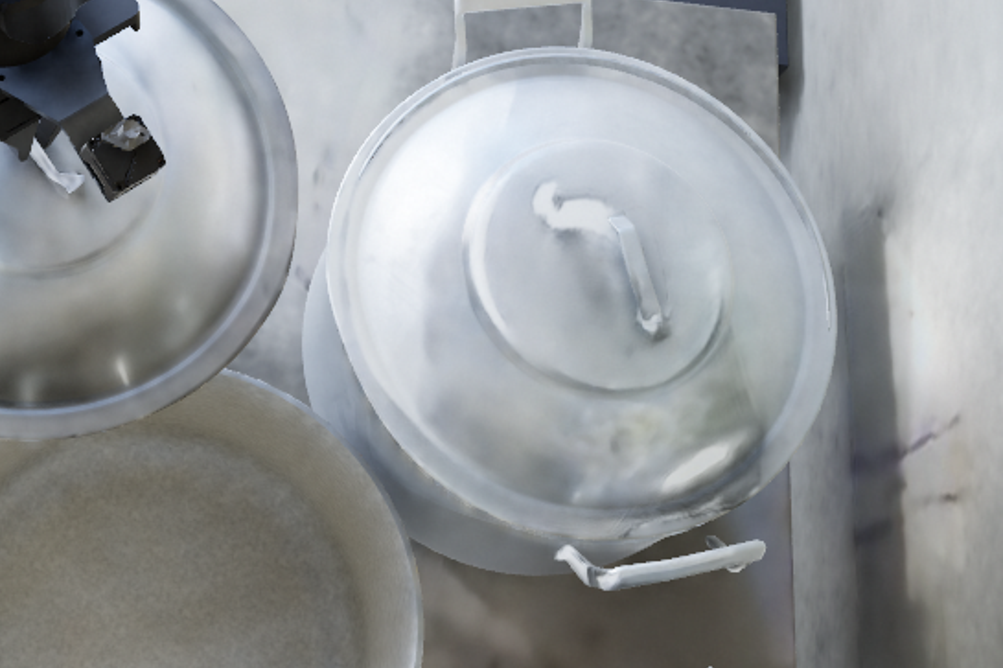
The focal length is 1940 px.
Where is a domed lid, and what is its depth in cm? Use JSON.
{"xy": [586, 282], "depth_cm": 97.3}
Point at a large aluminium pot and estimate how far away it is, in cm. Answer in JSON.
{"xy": [324, 383], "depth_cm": 105.1}
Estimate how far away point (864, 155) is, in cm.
136.2
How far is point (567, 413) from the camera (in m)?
0.962
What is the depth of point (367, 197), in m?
1.014
